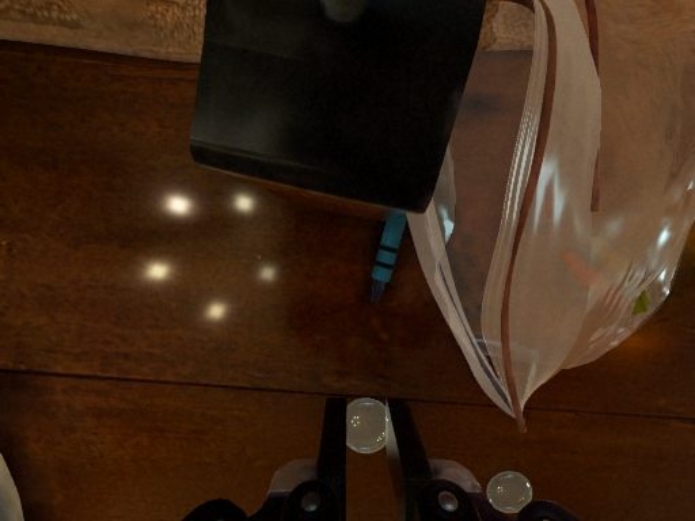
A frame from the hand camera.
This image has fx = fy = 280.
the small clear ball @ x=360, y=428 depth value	9.9cm
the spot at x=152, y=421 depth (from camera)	13.3cm
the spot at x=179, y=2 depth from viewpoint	10.5cm
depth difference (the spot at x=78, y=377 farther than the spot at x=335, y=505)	7.1cm
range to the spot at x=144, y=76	11.8cm
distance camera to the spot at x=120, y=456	13.5cm
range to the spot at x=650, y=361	12.9cm
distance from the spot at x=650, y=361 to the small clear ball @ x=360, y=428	13.8cm
